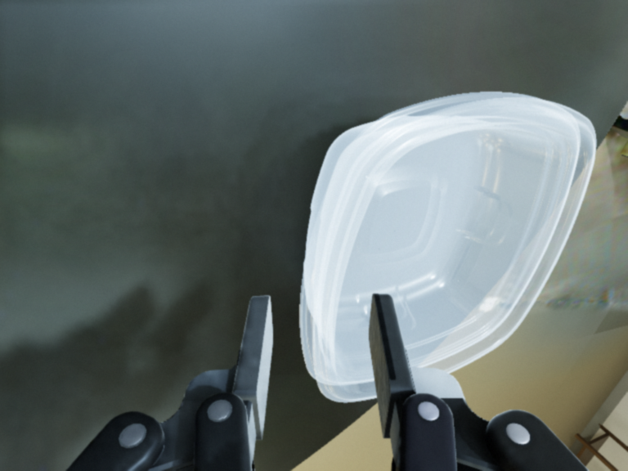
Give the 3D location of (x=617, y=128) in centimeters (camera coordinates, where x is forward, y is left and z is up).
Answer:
(160.6, -116.0, 40.8)

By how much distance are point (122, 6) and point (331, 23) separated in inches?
3.61

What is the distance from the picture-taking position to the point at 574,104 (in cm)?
30.7

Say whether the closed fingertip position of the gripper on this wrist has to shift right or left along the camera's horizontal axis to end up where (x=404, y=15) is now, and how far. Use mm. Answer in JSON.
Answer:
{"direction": "right", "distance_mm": 44}

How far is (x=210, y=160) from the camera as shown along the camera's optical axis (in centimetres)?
20.7

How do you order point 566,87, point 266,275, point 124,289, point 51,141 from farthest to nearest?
point 566,87 > point 266,275 > point 124,289 > point 51,141

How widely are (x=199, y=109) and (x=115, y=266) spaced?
0.09m

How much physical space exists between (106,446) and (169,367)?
0.585 feet

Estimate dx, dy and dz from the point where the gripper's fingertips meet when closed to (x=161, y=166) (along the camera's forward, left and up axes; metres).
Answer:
(0.055, 0.074, 0.060)

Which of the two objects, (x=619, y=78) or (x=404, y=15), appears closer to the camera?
(x=404, y=15)

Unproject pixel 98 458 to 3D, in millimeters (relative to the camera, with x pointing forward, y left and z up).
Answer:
(89, 45, -47)

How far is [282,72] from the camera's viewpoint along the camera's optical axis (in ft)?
0.66

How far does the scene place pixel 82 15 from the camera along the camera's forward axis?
6.22 inches

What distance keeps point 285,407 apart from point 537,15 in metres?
0.32

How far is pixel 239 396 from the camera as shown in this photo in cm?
10.2

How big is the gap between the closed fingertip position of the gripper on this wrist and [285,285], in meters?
0.13

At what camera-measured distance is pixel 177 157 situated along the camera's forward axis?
19.9 cm

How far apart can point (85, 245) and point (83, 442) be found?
0.14 m

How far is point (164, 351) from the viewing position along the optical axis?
252 mm

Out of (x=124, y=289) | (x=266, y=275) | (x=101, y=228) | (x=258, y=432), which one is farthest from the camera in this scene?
(x=266, y=275)

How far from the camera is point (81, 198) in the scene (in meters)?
0.19

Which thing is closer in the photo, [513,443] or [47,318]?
[513,443]

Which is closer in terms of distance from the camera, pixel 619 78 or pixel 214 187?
pixel 214 187

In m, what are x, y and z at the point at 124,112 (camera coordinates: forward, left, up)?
(0.180, 0.081, 0.053)

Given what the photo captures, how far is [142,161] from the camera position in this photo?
193mm

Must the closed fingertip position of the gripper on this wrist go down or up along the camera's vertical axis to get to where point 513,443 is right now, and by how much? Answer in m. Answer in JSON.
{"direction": "down", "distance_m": 0.017}
